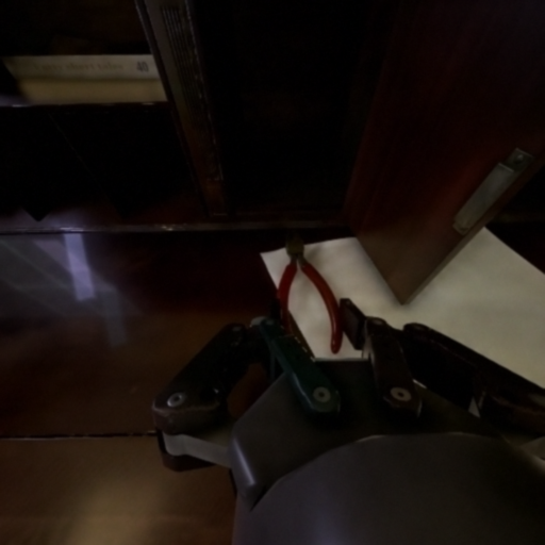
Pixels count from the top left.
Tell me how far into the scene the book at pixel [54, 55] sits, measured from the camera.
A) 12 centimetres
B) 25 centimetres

B

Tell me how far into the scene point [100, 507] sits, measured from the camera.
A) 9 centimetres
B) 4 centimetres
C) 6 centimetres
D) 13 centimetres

D

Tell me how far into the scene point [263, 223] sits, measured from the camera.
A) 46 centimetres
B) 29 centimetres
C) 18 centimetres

B

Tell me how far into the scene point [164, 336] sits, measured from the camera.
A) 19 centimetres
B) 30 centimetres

A

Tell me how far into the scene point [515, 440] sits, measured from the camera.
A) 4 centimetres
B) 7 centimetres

B

